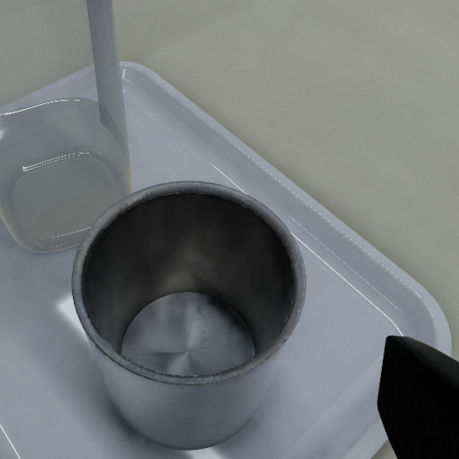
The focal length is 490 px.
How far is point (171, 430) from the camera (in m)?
0.169
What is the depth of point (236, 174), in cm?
27.3
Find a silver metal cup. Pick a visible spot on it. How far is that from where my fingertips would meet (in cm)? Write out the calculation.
Where the fingertips would meet: at (186, 374), depth ~ 12.2 cm
Silver metal cup: at (200, 319), depth ~ 20.9 cm
Ahead = object depth - fingertip depth = 20.9 - 12.2 = 8.7 cm
Right of the fingertips ~ 0.4 cm
Down from the fingertips ~ 0.2 cm
Total distance = sqrt(ahead**2 + right**2 + down**2) = sqrt(8.7**2 + 0.4**2 + 0.2**2) = 8.7 cm
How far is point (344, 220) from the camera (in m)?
0.262
